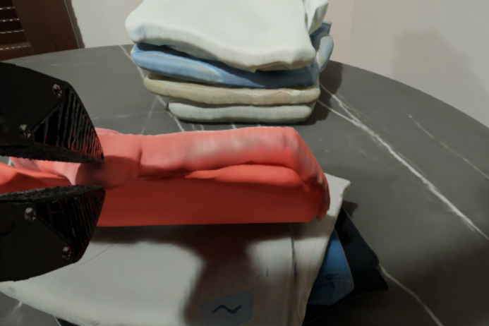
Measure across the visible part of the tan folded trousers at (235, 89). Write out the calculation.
Real span ≈ 27.1 cm
Opposite edges: (146, 88), (320, 90)
Span in pixels = √((320 - 146)² + (90 - 88)²) = 174 px
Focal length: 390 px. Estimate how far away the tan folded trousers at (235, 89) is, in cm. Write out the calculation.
Depth = focal length · real span / span in pixels = 390 · 27.1 / 174 = 60.7 cm
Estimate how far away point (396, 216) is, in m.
0.465
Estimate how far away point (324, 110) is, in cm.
67.5
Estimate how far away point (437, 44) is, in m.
1.000
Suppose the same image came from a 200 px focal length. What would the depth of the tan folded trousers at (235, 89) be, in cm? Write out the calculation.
Depth = focal length · real span / span in pixels = 200 · 27.1 / 174 = 31.1 cm
